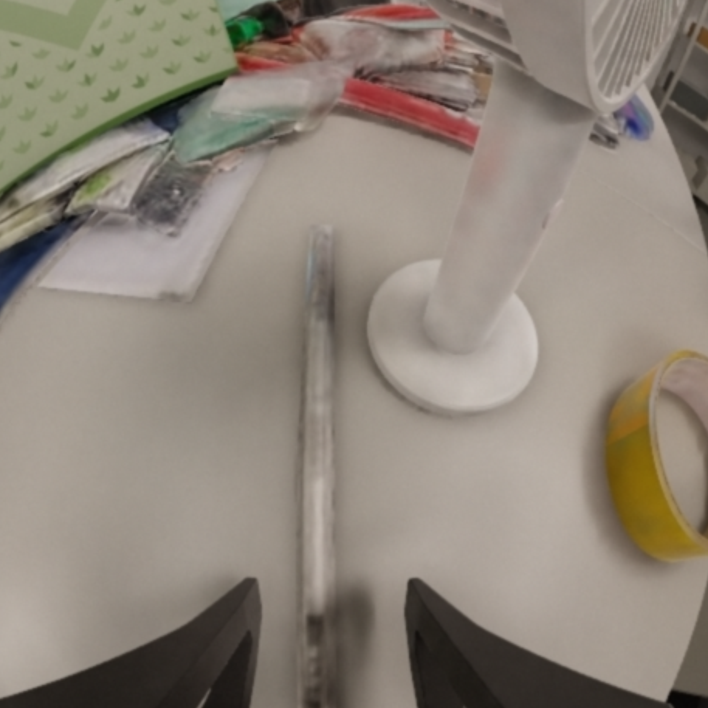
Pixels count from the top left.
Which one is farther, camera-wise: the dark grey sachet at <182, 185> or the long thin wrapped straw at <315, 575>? The farther one is the dark grey sachet.
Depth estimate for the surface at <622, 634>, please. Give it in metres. 0.098 m, roughly.
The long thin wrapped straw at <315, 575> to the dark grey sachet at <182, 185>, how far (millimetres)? Best guess: 202 mm.
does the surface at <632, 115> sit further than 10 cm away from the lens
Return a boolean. true
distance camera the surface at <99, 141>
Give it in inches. Roughly 7.1 in from the viewpoint.
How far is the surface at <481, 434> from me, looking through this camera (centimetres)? Estimated at 13.8 cm.
